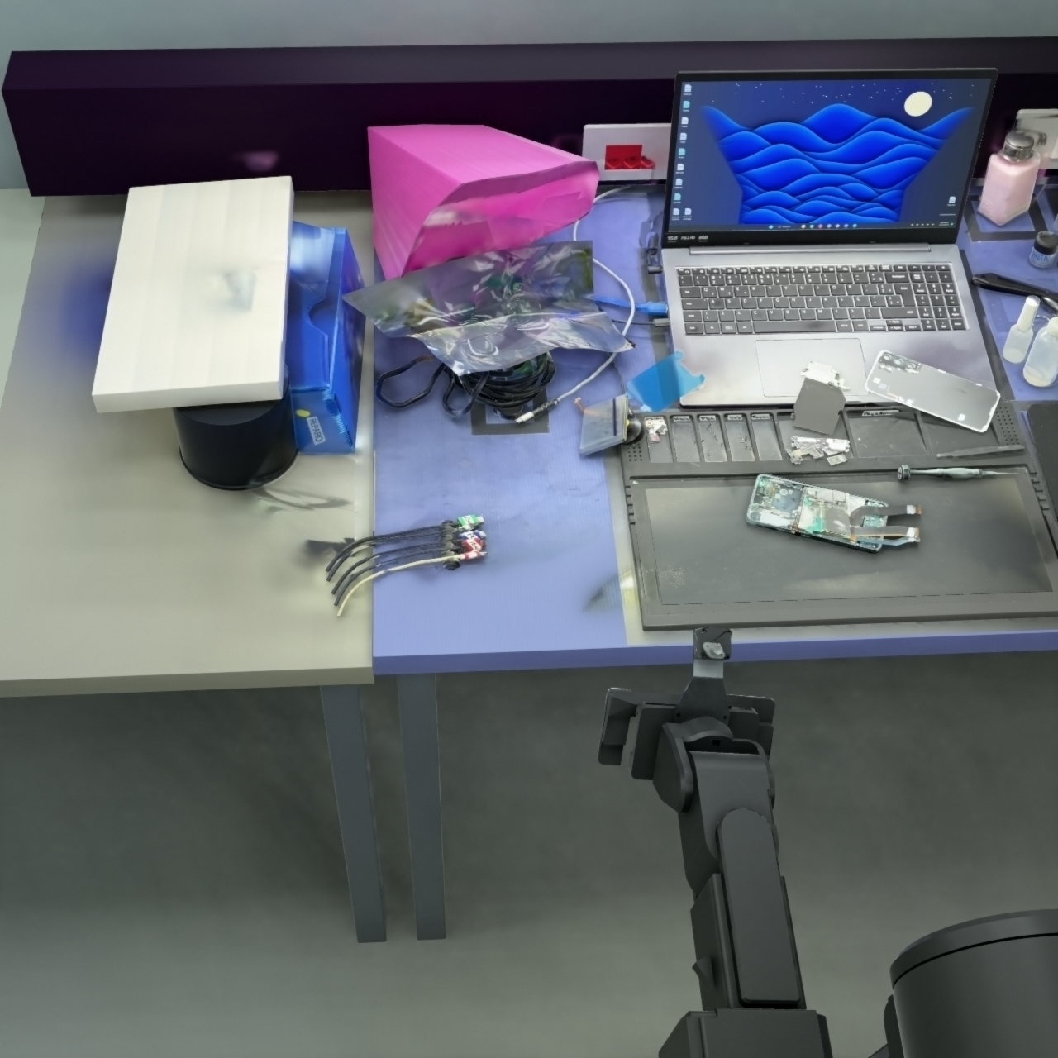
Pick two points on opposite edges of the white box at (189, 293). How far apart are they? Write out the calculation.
True size ≈ 19.8 cm
Edge pixels: (110, 289), (287, 300)
Apparent size = √((287 − 110)² + (300 − 289)²) = 177 px
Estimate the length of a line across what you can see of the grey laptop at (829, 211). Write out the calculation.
True size ≈ 32.7 cm
Edge pixels: (828, 69), (831, 366)
Apparent size = √((831 − 828)² + (366 − 69)²) = 297 px
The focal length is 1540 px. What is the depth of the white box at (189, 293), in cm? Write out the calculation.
Depth = focal length × true size / apparent size = 1540 × 19.8 / 177 = 172.3 cm
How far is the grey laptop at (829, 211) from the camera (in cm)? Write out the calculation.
Depth = focal length × true size / apparent size = 1540 × 32.7 / 297 = 169.6 cm
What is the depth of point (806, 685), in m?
2.384
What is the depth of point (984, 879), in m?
2.184
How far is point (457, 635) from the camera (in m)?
1.525
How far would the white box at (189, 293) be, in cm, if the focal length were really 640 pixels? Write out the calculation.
Depth = focal length × true size / apparent size = 640 × 19.8 / 177 = 71.6 cm
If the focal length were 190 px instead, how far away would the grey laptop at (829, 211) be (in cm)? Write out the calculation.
Depth = focal length × true size / apparent size = 190 × 32.7 / 297 = 20.9 cm
